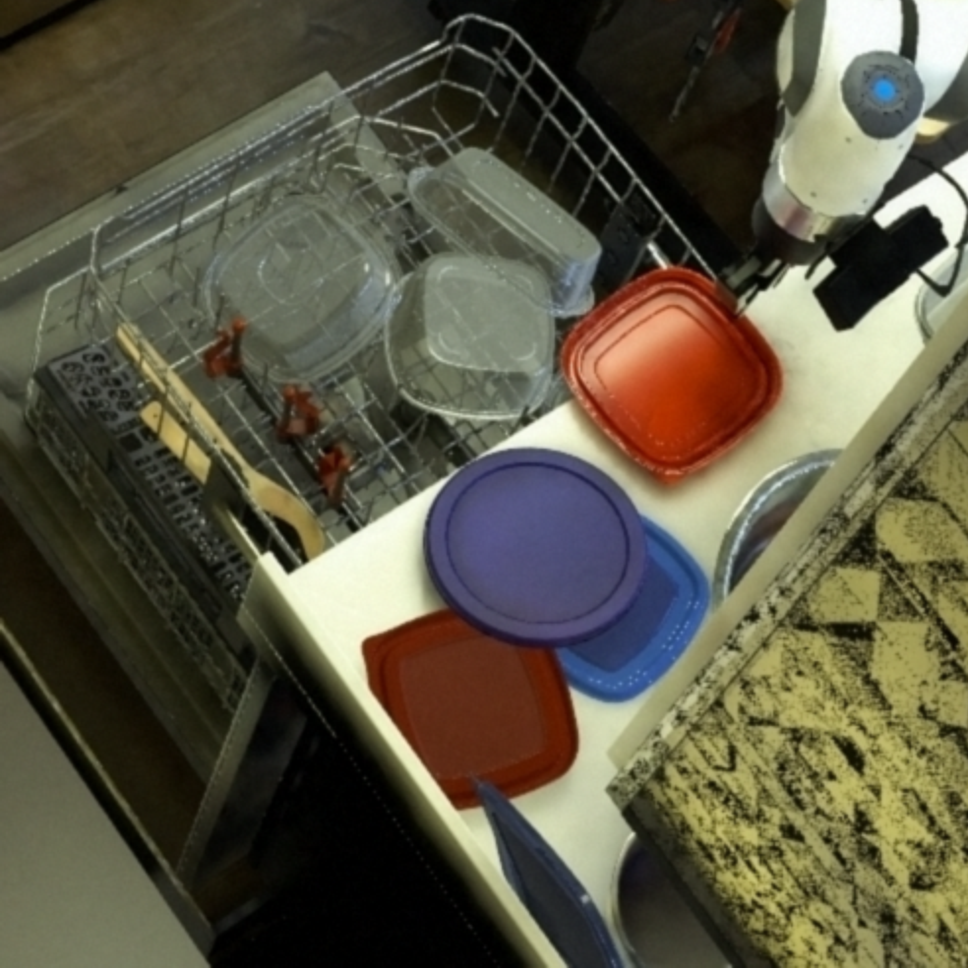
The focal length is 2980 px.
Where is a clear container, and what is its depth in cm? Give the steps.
Pixel: (463, 347)
Edges: (441, 415), (497, 279)
Span in the image = √((497 - 441)² + (415 - 279)²) = 147 px
Actual span ≈ 14.4 cm
Distance from the camera = focal length × actual span / span in the image = 2980 × 14.4 / 147 = 291.9 cm
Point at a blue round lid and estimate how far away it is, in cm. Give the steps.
Pixel: (534, 528)
Edges: (423, 547), (647, 547)
Span in the image = 647 - 423 = 224 px
Actual span ≈ 18.9 cm
Distance from the camera = focal length × actual span / span in the image = 2980 × 18.9 / 224 = 251.4 cm
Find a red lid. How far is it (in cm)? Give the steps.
Pixel: (660, 396)
Edges: (604, 303), (741, 440)
Span in the image = √((741 - 604)² + (440 - 303)²) = 194 px
Actual span ≈ 17.1 cm
Distance from the camera = focal length × actual span / span in the image = 2980 × 17.1 / 194 = 262.7 cm
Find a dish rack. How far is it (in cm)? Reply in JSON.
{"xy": [423, 445], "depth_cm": 299.2}
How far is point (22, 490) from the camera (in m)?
3.216
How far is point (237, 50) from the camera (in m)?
3.698
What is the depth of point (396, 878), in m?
2.745
